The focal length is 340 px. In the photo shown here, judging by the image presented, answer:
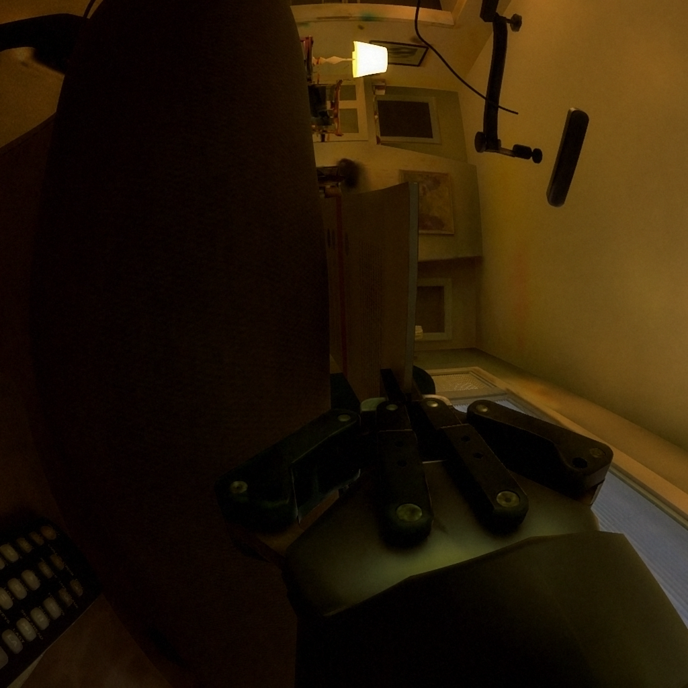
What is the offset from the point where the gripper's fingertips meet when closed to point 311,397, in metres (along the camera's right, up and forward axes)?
(-0.044, -0.010, 0.027)

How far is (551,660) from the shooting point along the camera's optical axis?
20 millimetres

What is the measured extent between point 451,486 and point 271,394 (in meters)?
0.10

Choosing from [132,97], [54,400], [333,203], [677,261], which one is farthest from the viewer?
[677,261]

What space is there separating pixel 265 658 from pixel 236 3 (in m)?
0.42

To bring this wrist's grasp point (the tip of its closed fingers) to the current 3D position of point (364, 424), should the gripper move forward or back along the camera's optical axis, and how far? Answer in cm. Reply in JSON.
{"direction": "back", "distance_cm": 4.7}

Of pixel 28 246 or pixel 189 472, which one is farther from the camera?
pixel 28 246

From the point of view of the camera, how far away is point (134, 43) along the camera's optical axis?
0.341 ft

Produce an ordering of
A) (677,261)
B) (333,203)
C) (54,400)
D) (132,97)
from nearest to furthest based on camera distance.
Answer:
1. (132,97)
2. (54,400)
3. (333,203)
4. (677,261)

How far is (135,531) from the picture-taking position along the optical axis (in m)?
0.15

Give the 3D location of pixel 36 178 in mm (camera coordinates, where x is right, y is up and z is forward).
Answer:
(-352, 190, 245)

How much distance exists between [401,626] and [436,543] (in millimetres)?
38

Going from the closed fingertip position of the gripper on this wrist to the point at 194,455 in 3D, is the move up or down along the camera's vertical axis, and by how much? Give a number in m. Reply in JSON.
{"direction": "down", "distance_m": 0.030}

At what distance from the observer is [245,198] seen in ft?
0.47

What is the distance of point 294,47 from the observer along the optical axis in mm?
170

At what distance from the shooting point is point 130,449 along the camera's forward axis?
13.6 centimetres

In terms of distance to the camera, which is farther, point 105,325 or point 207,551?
point 207,551

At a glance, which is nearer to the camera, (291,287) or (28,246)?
(291,287)

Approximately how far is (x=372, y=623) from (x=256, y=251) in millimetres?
148

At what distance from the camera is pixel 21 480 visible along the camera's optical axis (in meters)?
0.10

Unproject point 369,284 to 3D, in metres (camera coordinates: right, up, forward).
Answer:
(0.015, 0.035, 0.199)

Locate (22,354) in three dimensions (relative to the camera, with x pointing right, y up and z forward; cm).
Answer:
(-38.9, -1.3, 28.4)

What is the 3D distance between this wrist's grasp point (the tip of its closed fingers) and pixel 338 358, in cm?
14.5

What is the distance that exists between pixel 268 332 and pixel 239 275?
1.23 inches

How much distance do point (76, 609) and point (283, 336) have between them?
0.17 m

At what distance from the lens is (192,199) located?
12.7 cm

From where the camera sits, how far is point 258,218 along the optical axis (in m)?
0.15
